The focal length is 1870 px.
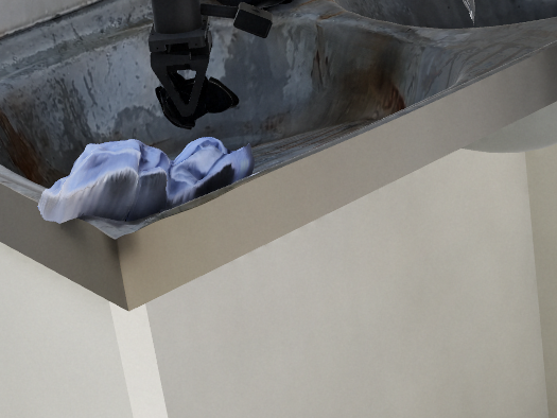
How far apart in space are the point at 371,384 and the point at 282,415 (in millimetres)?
178

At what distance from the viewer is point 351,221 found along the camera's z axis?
280.5cm

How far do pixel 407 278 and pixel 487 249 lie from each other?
0.562 ft

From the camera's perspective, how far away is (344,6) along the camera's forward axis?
8.260ft

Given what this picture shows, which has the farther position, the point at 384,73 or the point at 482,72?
the point at 384,73

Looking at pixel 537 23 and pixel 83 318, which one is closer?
pixel 83 318

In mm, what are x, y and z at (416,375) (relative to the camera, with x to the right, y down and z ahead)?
(220, 265, 2985)

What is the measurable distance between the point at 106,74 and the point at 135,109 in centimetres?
5.9

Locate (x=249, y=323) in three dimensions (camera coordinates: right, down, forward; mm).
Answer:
(-42, 166, 2731)

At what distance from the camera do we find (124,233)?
1.783 m

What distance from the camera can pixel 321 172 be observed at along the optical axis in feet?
6.275

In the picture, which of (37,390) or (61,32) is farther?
(61,32)

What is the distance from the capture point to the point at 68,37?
237.6 cm

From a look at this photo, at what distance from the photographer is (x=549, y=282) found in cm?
308.2

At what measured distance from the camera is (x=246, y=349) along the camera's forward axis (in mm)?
2741

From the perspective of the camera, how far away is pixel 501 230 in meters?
3.019

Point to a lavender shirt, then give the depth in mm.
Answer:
[111, 169], 1823 mm

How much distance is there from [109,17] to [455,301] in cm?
86.5
